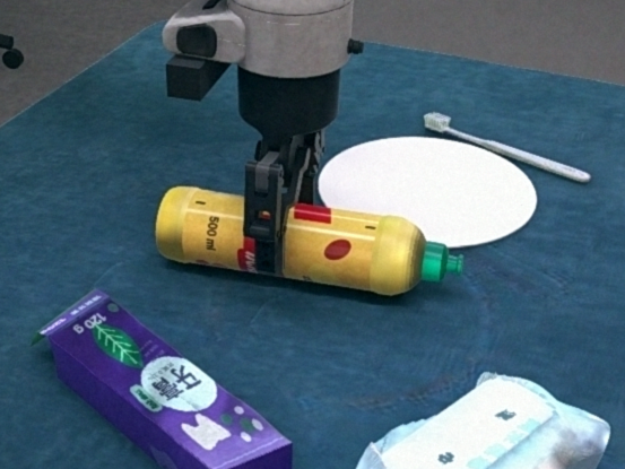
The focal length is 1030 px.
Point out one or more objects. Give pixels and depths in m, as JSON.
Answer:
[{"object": "purple toothpaste box", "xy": [231, 446], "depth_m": 0.632}, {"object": "white toothbrush", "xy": [431, 118], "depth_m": 1.066}, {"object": "yellow bottle", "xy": [366, 249], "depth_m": 0.792}]

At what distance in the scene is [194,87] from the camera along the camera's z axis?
0.728 m

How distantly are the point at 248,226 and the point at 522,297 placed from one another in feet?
0.784

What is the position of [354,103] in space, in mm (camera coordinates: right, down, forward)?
(46, -144, 1130)

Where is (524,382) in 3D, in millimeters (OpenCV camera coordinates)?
(133, 93, 643)

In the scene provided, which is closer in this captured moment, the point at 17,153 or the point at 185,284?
the point at 185,284

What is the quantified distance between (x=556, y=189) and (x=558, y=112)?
17.4 cm

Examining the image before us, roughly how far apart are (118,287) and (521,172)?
411 millimetres

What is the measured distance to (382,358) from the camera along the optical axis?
760mm

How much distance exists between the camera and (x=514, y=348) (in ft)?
2.536

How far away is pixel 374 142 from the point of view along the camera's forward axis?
1.042m

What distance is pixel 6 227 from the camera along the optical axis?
35.41 inches

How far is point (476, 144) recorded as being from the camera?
1055 millimetres

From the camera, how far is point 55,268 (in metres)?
0.849

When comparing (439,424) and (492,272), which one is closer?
(439,424)

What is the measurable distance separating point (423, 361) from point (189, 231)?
0.699 ft

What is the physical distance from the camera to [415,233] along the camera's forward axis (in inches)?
31.49

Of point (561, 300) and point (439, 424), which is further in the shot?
point (561, 300)
